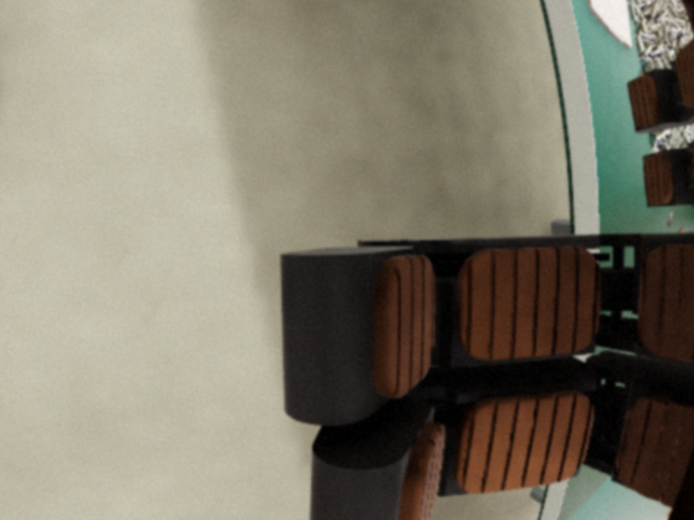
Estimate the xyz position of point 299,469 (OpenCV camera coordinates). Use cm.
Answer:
(-12.0, 60.6, 115.2)

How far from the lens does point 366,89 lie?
1015 mm

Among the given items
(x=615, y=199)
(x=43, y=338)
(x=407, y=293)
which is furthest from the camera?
(x=43, y=338)

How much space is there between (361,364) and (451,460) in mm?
34

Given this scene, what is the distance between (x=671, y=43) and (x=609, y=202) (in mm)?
222

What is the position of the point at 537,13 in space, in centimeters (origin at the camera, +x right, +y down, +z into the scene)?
(72.4, -86.8, 130.4)

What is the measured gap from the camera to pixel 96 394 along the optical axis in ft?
2.721

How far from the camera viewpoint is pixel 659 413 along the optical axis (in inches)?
2.22

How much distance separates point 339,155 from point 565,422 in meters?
0.989

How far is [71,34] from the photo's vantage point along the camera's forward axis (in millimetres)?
657

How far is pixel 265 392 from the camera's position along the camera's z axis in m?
1.043

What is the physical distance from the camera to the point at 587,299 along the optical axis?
6.5 cm

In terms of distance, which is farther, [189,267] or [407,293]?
[189,267]

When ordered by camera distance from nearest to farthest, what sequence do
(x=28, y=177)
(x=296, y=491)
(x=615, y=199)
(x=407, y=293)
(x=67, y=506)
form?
(x=407, y=293)
(x=615, y=199)
(x=28, y=177)
(x=67, y=506)
(x=296, y=491)

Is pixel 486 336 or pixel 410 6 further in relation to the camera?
pixel 410 6

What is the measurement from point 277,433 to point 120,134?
836mm

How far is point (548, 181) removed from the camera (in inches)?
57.29

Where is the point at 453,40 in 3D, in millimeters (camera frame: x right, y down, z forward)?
(326, -626, 1126)

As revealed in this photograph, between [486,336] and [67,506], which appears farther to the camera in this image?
[67,506]

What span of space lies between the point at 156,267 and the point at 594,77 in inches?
33.00

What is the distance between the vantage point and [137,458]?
90.6 centimetres

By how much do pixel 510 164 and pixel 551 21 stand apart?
1.107 m

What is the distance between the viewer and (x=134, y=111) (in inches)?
29.99
